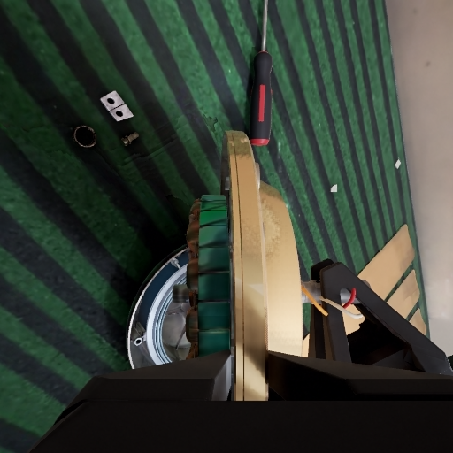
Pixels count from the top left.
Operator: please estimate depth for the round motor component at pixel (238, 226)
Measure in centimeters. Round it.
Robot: approx. 10cm
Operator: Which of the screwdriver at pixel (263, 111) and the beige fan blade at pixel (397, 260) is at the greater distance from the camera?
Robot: the beige fan blade
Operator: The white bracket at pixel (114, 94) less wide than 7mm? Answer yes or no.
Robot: no
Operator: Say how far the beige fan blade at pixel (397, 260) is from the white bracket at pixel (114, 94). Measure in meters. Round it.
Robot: approx. 0.70m
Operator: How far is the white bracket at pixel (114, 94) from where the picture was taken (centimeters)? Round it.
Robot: approx. 27cm
